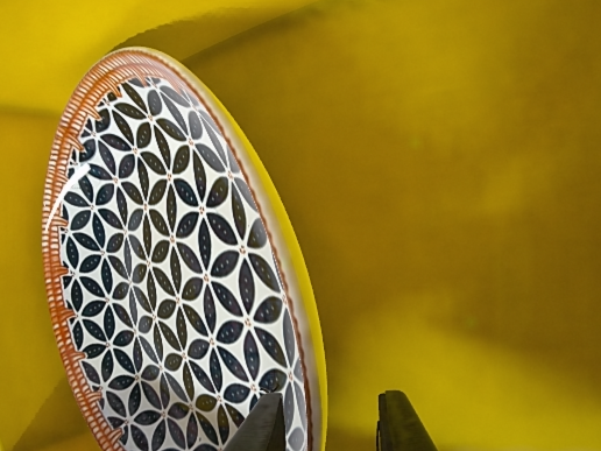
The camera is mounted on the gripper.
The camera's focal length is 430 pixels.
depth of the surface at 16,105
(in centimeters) 22.1
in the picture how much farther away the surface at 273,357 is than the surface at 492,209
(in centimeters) 4.5
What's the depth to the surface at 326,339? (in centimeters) 14.0
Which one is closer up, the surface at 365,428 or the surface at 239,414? surface at 365,428
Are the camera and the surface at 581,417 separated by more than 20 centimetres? Nope
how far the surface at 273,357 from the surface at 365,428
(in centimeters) 3.9
